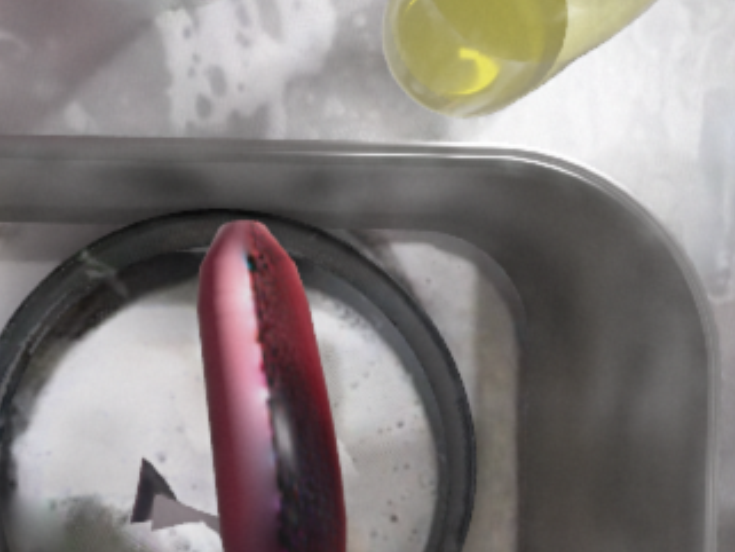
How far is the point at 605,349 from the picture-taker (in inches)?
12.14

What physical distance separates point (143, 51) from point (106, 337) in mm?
187

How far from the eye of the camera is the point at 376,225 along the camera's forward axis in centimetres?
36.2

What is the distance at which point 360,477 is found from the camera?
1.142 feet

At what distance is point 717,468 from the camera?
24.6 centimetres

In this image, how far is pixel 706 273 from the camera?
0.25m

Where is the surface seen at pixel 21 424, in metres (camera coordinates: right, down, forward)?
(-0.211, 0.089, 0.324)

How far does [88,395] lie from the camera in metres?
0.33

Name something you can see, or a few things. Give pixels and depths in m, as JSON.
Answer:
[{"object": "red utensil", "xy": [266, 456], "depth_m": 0.077}, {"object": "steel sink", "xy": [617, 374], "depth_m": 0.299}]

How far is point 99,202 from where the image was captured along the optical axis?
1.023 ft

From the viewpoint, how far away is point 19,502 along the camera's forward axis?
319 millimetres

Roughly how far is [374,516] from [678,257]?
0.703 ft

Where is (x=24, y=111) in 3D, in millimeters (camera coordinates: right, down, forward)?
(-136, -64, 213)

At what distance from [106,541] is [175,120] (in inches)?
9.97
